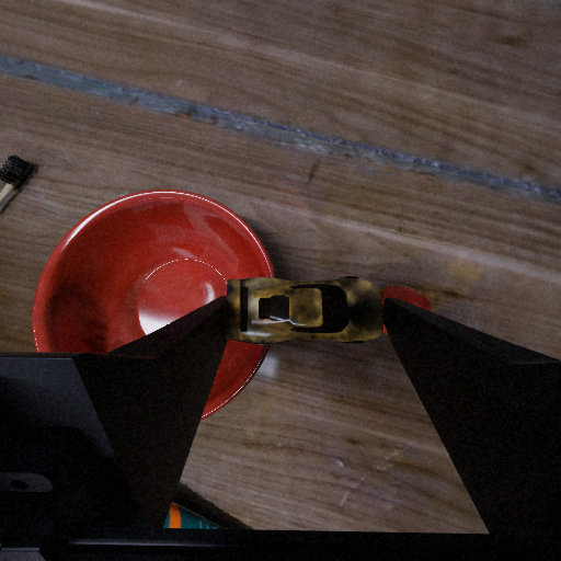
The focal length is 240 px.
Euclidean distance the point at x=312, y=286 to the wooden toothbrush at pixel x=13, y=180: 30.5 cm
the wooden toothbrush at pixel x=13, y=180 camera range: 22.2 cm
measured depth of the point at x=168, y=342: 6.4 cm
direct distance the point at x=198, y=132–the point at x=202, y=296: 16.9 cm
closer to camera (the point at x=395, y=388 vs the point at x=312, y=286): The point at x=312, y=286
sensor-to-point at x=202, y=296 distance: 21.0 cm
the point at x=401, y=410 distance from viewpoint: 20.5 cm
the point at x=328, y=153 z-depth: 24.0 cm
